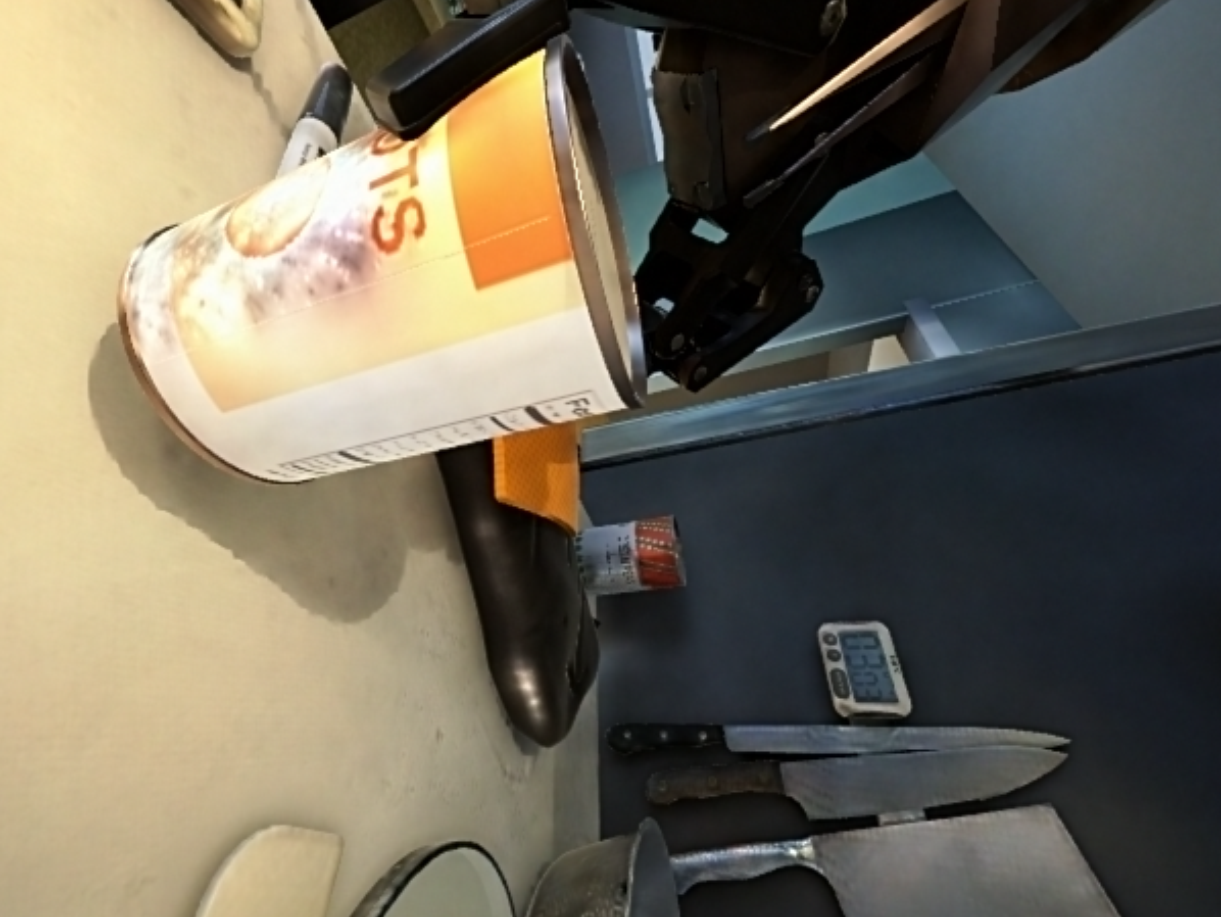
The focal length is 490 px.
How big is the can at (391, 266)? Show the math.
True size ≈ 12.8 cm
Edges: (118, 328), (620, 216)
Size in the image = sqrt((620 - 118)^2 + (328 - 216)^2) = 514 px
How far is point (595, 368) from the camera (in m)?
0.098
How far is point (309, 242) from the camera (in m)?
0.096
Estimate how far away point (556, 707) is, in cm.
31.8
